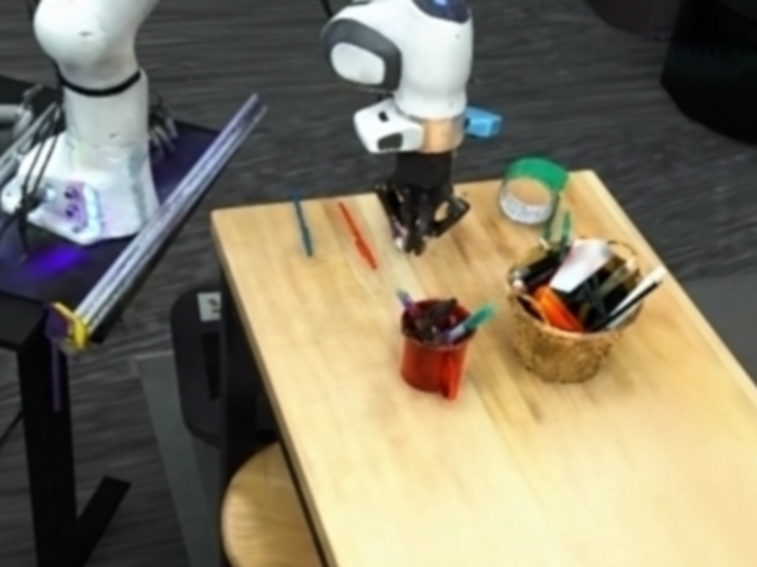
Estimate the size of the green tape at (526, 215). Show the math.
Physical size ≈ 9.7 cm
Edge pixels: (514, 221), (544, 160)
Apparent size = √((544 - 514)² + (221 - 160)²) = 68 px
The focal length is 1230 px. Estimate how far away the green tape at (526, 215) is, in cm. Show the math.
Distance from the camera = focal length · physical size / apparent size = 1230 · 9.7 / 68 = 175.5 cm
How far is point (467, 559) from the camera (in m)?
1.301
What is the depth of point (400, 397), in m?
1.476
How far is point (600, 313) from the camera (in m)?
1.483
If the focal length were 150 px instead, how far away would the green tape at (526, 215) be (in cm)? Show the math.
Distance from the camera = focal length · physical size / apparent size = 150 · 9.7 / 68 = 21.4 cm
